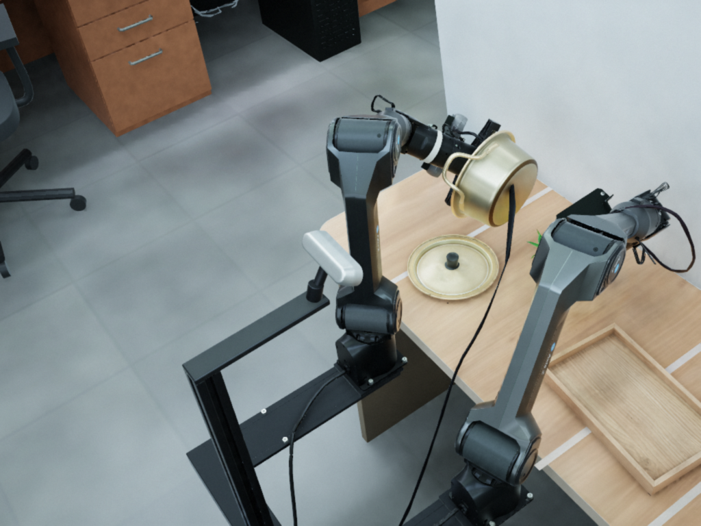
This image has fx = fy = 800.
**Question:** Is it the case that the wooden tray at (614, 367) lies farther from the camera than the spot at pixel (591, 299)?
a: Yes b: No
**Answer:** a

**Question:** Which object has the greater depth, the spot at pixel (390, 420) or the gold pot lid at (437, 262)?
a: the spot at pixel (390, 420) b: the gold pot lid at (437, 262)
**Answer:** a

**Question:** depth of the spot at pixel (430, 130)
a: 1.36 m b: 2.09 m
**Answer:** a

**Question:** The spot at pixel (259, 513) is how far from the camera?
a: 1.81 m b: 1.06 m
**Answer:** b

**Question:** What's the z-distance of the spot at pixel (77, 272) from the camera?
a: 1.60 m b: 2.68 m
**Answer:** b

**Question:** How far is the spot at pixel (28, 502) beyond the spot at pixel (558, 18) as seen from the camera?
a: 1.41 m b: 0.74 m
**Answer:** b

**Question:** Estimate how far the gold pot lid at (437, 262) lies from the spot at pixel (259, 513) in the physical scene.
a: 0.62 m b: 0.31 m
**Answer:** a

